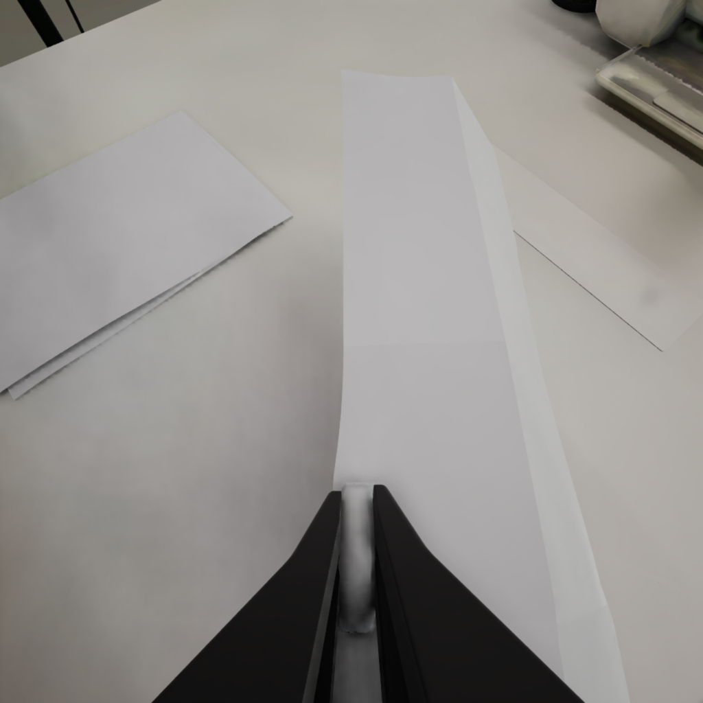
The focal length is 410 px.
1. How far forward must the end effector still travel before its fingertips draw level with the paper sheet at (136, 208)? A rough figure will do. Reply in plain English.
Along the tool axis, the paper sheet at (136, 208) sits beyond the tool tip by 0.36 m.
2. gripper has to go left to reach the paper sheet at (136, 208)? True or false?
true
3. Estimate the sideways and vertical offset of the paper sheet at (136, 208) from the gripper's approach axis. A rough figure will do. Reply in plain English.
In the gripper frame, pointing the fingers straight at the paper sheet at (136, 208) calls for a shift of 0.23 m to the left and 0.05 m up.
